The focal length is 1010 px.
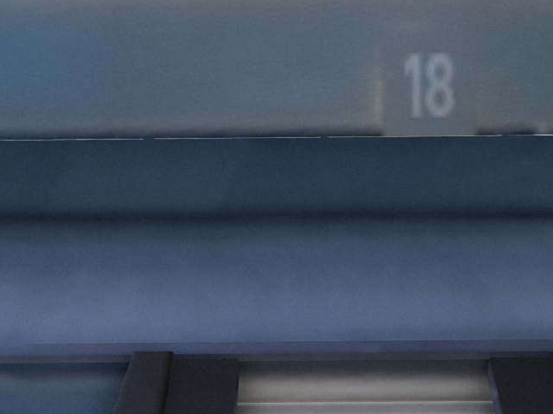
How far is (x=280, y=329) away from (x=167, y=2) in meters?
0.07

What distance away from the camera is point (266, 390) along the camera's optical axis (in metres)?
0.12

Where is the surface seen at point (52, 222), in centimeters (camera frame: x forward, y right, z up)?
(18.5, -4.1, -0.3)

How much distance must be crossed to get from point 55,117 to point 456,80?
4.9 cm

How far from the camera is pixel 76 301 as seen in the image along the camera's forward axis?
0.17 meters

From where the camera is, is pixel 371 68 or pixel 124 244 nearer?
pixel 371 68

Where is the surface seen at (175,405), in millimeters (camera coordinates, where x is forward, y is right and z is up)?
(111, -11, -22)

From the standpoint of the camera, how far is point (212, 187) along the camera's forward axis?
18.0cm

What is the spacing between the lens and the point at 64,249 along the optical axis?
0.18m

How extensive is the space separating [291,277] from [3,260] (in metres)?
0.05

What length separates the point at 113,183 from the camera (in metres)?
0.18

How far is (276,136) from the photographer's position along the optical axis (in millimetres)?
127

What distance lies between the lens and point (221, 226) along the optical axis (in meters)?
0.18

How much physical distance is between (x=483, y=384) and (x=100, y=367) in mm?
46

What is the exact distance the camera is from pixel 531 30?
0.12 meters

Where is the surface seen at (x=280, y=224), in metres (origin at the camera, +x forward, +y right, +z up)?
(0.183, 0.001, -0.003)

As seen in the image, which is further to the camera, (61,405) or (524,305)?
(524,305)

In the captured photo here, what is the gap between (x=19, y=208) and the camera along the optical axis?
0.18 metres

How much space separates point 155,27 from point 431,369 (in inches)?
2.02

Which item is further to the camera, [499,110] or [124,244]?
[124,244]

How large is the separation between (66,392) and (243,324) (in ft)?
0.15
